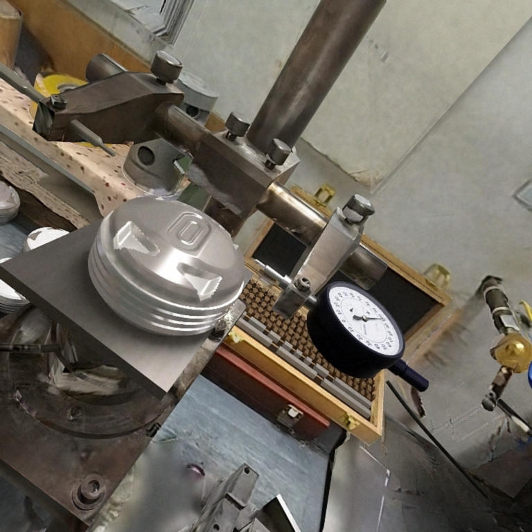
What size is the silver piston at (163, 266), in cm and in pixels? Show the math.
Real span: about 7.7 cm
Opposite edges: (97, 233), (235, 302)
Span in pixels = sqrt((235 - 97)^2 + (302 - 233)^2) = 154 px
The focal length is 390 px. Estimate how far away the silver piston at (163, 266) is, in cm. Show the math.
Depth = focal length * real span / span in pixels = 390 * 7.7 / 154 = 19.5 cm
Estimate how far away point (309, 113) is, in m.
0.308
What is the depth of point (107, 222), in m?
0.194
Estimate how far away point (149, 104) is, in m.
0.286
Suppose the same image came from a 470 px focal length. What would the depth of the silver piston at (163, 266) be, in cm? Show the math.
Depth = focal length * real span / span in pixels = 470 * 7.7 / 154 = 23.5 cm
